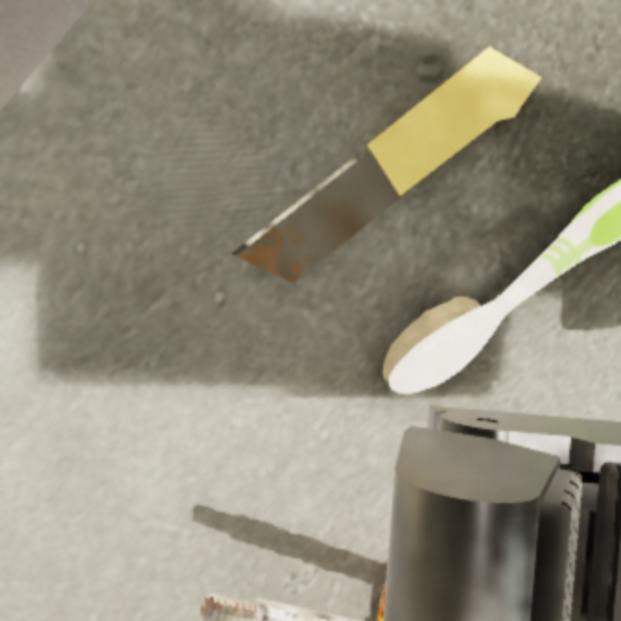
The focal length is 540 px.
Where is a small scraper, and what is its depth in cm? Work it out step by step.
Pixel: (411, 152)
Edges: (265, 270), (521, 65)
Size in the image = √((521 − 265)² + (270 − 65)²) = 328 px
Real size ≈ 9.9 cm
Depth = focal length × real size / size in the image = 540 × 9.9 / 328 = 16.3 cm
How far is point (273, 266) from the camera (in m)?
0.158
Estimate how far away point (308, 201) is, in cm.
15.7
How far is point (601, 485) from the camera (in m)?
0.063
